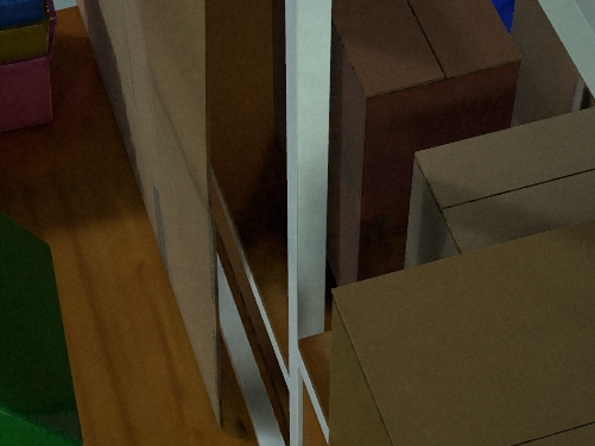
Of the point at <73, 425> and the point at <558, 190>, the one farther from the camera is the point at <73, 425>.
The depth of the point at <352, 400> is 1.09 m.
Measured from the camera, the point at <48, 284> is 1.54 m away.
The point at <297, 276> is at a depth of 1.28 m.
